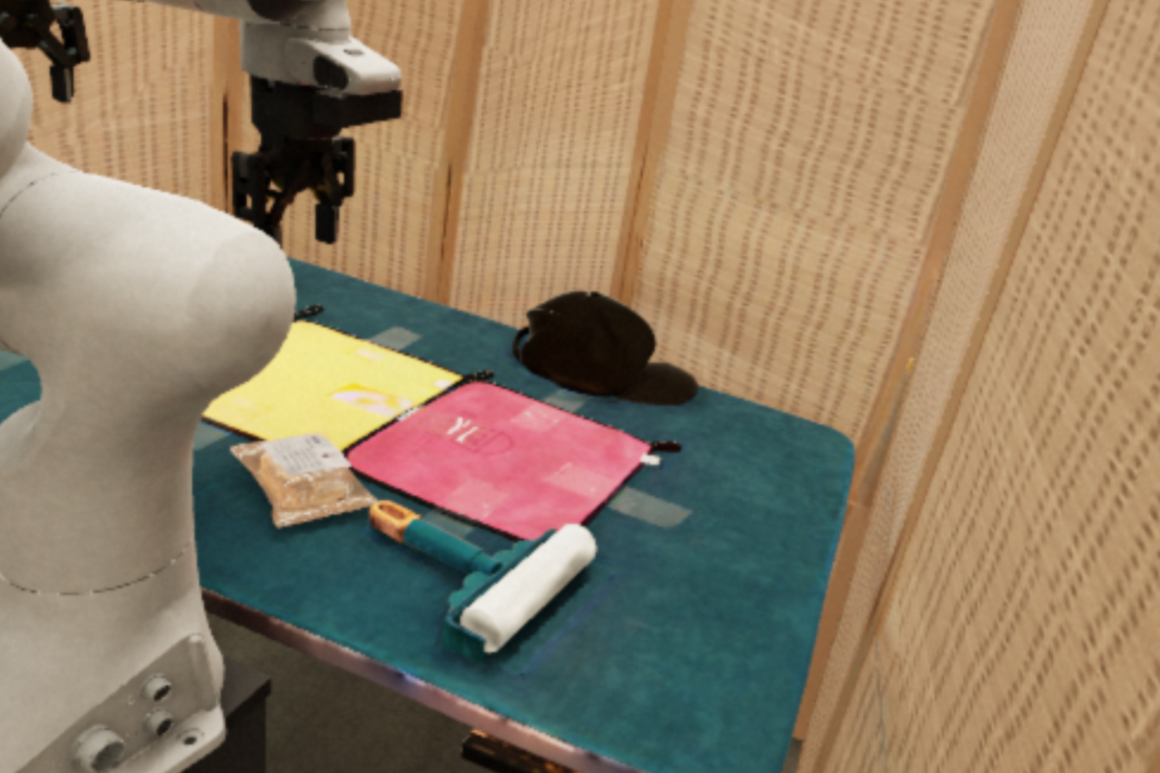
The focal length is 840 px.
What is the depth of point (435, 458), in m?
0.99
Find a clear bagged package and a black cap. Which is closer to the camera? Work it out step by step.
Clear bagged package: at (309, 473), depth: about 85.3 cm
Black cap: at (575, 337), depth: about 120.6 cm
Compare the depths: 85.3 < 120.6
Closer: clear bagged package
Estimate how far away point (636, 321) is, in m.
1.27
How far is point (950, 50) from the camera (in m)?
1.21
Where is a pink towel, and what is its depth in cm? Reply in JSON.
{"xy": [494, 487], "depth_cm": 95.7}
